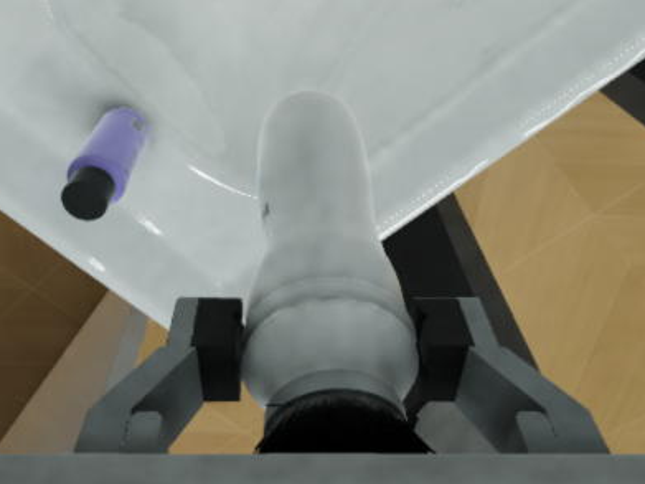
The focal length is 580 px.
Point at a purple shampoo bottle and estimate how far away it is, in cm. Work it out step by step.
Position in the image: (111, 149)
Endpoints: (87, 138), (136, 165)
Apparent span = sqrt((136 - 87)^2 + (165 - 138)^2) = 56 px
Physical span ≈ 3.9 cm
Distance from the camera = focal length * physical span / apparent span = 580 * 3.9 / 56 = 40.4 cm
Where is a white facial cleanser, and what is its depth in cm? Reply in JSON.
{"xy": [306, 286], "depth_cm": 12.1}
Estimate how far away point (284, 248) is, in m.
0.14
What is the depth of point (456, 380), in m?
0.13
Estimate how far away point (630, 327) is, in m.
1.60
